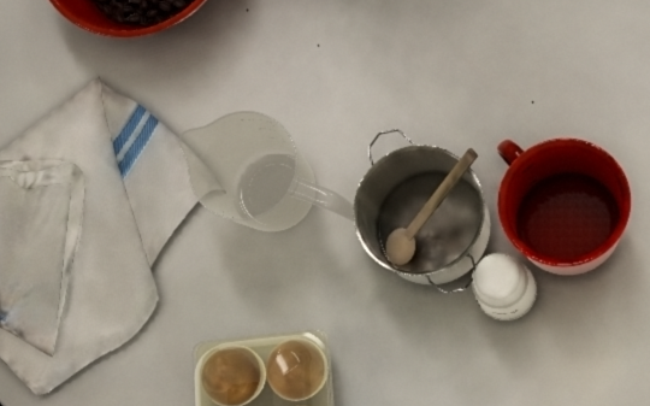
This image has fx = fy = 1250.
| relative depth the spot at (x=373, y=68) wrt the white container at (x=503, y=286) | 5.1 inches |
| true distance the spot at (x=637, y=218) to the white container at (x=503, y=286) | 5.2 inches |
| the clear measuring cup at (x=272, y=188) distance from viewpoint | 38.7 inches |
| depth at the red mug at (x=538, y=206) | 36.6 inches |
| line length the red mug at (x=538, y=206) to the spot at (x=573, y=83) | 3.9 inches |
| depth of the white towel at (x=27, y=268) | 39.8 inches |
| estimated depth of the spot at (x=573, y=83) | 37.2 inches |
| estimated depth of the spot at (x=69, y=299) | 39.4 inches |
